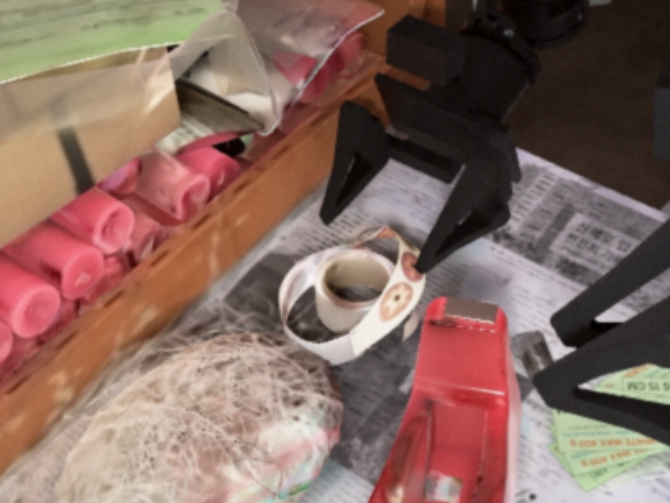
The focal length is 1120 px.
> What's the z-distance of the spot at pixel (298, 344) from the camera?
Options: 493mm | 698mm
698mm
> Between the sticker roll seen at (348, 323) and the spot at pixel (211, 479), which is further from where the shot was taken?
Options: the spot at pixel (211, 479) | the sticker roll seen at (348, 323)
the sticker roll seen at (348, 323)
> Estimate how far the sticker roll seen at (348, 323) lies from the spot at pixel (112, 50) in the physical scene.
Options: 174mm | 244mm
244mm
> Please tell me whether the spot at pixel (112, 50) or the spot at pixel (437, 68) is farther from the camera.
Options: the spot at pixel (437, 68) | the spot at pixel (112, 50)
the spot at pixel (437, 68)
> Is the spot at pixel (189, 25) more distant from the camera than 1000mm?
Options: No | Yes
No
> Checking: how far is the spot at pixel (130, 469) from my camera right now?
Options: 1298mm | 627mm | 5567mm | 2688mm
627mm
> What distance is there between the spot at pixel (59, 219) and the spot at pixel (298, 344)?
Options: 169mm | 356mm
169mm
